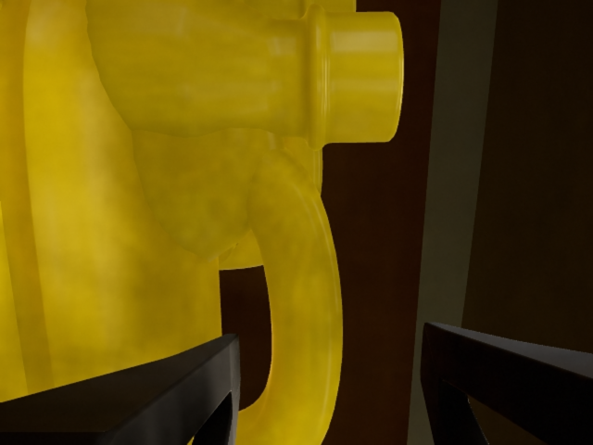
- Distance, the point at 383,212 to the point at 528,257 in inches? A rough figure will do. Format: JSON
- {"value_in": 9}
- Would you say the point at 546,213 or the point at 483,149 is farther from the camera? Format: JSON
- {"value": "point at 483,149"}
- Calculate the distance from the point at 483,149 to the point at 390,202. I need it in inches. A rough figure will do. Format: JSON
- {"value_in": 6}
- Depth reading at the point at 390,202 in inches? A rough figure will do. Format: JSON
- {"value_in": 20}
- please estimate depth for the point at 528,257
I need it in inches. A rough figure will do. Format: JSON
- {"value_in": 12}
